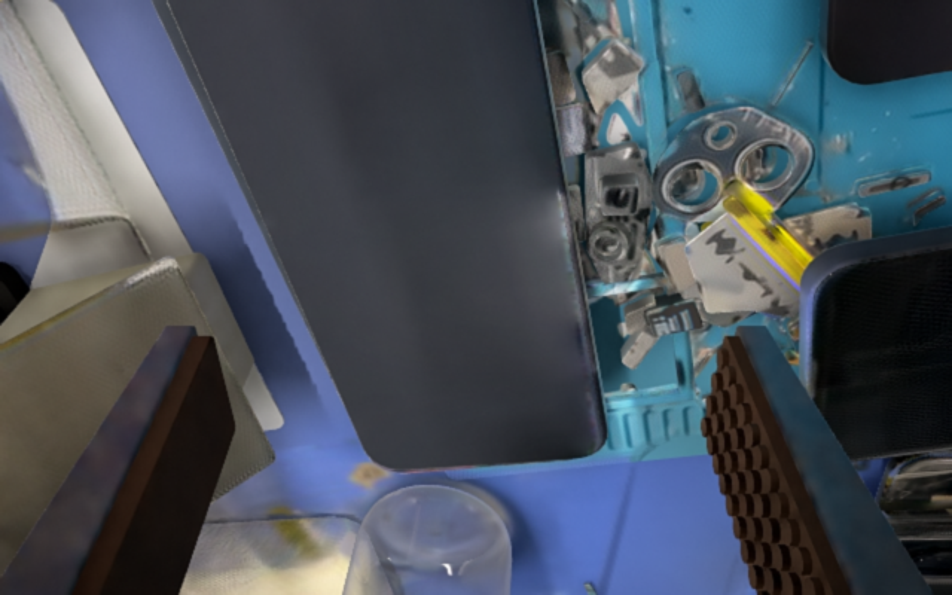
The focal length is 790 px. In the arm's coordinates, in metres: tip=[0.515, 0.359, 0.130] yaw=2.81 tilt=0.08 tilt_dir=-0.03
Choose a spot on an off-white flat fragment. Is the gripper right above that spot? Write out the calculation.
Off-white flat fragment: pixel (772, 286)
Spot straight below the gripper: (486, 187)
Error right in the image ≈ 0.075 m
Error up in the image ≈ -0.037 m
Image right, in the arm's axes = (cos(yaw), sin(yaw)) = (cos(2.81), sin(2.81)) = (-0.946, 0.326)
Image up, in the arm's axes = (-sin(yaw), cos(yaw)) = (-0.326, -0.946)
Move = error right × image right + error up × image up = 0.075 × (-0.946, 0.326) + (-0.037) × (-0.326, -0.946) = (-0.059, 0.059) m
Target = tip + move = (0.515, 0.359) + (-0.059, 0.059) = (0.456, 0.418) m
Length of the move = √((-0.059)² + 0.059²) = 0.083 m
Lined up (within 0.02 m)? 0.083 ≥ 0.02, so no
